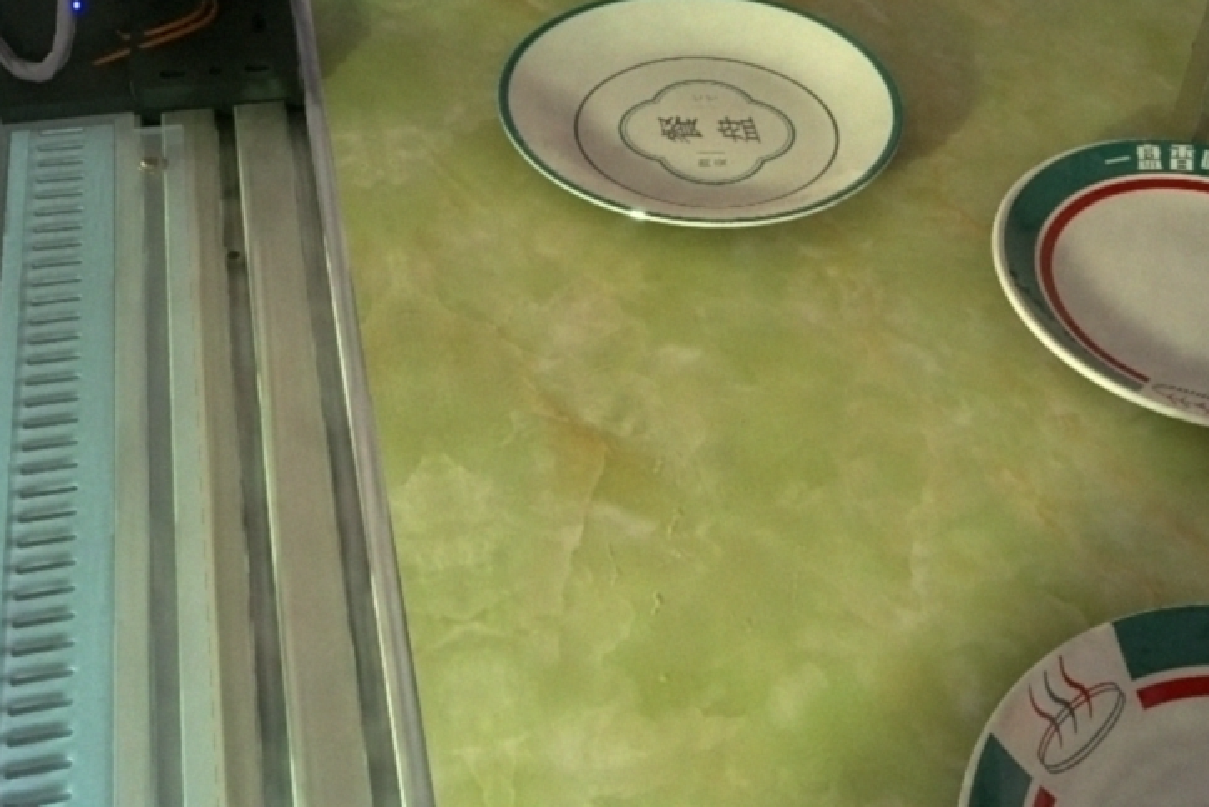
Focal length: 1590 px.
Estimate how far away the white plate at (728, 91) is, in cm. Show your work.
Actual span ~ 17.9 cm
Edge pixels: (499, 108), (903, 108)
Apparent span = 903 - 499 = 404 px
Depth = focal length * actual span / apparent span = 1590 * 17.9 / 404 = 70.4 cm
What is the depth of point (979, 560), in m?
0.555
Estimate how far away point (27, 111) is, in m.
0.676
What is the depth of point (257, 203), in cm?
65.8
